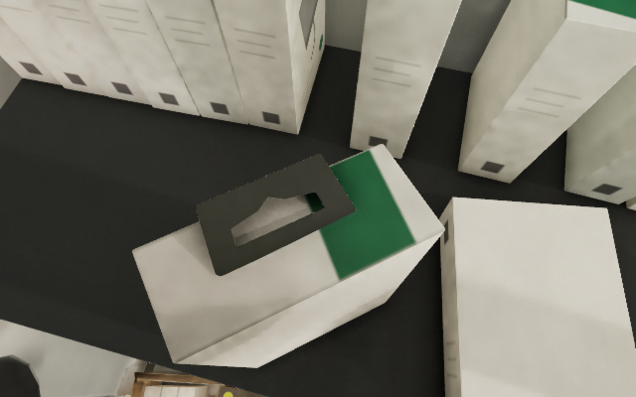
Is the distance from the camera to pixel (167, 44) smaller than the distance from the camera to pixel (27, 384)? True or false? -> false
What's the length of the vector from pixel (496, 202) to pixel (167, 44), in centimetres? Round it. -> 25 cm
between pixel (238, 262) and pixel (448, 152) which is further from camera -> pixel (448, 152)
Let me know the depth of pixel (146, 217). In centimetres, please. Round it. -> 31 cm
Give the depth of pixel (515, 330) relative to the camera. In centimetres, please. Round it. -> 23 cm
